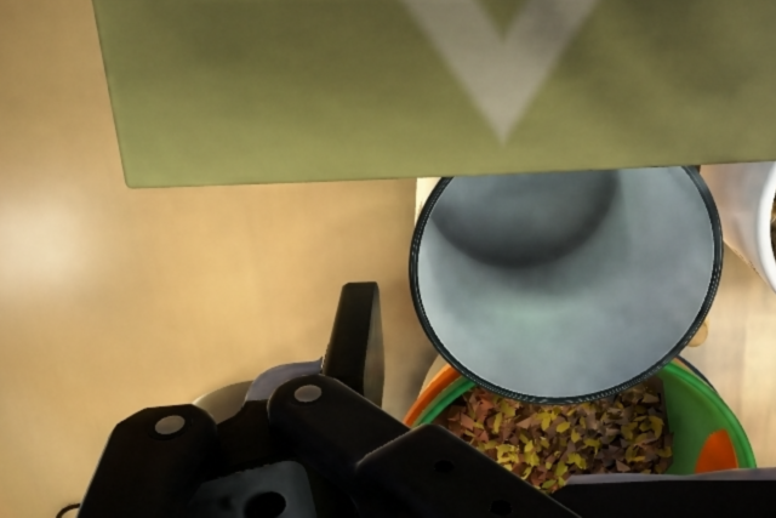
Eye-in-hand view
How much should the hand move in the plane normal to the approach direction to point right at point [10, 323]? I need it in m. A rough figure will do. Left 0.19 m, down 0.06 m.
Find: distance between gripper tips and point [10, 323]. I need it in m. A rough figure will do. 0.22 m.
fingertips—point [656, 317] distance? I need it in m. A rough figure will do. 0.04 m.
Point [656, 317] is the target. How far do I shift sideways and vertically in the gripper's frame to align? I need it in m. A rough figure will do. Right 0.03 m, down 0.02 m.
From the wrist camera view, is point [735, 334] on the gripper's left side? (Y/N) N.
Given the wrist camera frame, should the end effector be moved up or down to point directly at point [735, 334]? Down.
